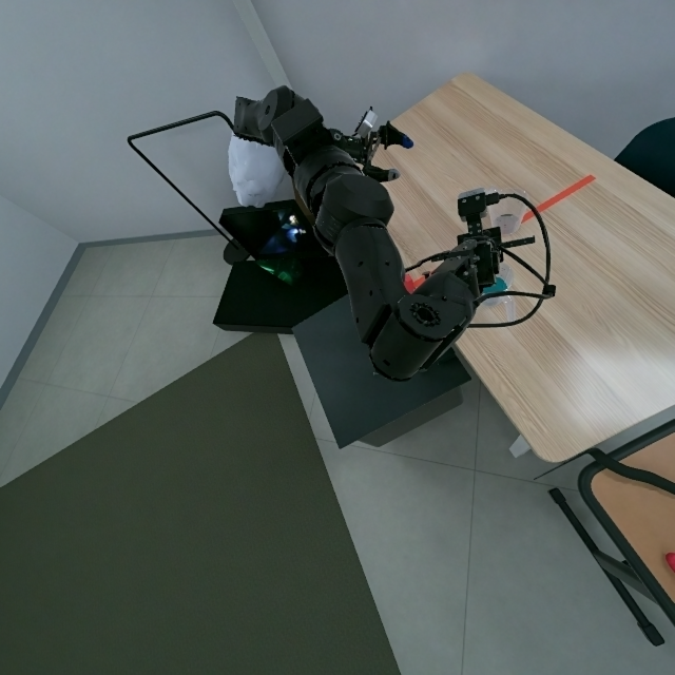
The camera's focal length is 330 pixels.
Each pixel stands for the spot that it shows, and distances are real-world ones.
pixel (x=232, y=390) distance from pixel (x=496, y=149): 1.710 meters
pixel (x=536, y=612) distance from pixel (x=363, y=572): 0.621 meters
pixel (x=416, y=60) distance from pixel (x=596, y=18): 0.548 meters
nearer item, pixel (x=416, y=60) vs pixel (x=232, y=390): Pixel (x=416, y=60)
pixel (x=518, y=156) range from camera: 0.983 meters
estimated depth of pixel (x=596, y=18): 1.028 meters
